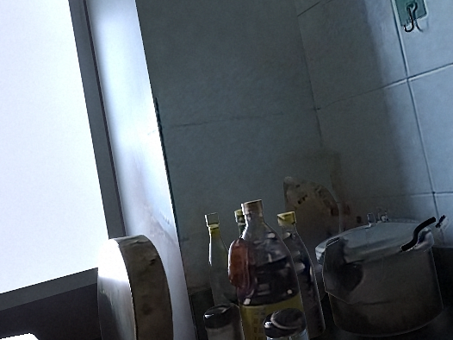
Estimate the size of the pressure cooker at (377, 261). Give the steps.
True size ~ 24.1 cm
Opposite edges: (373, 213), (384, 336)
Size in the image = sqrt((384 - 373)**2 + (336 - 213)**2) = 123 px
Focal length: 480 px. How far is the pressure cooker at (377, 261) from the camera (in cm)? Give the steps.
Depth = focal length * true size / size in the image = 480 * 24.1 / 123 = 94.0 cm
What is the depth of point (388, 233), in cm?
93.1
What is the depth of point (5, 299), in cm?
117.1
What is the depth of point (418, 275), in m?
0.90
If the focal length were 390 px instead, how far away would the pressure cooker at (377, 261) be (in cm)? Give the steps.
Depth = focal length * true size / size in the image = 390 * 24.1 / 123 = 76.4 cm
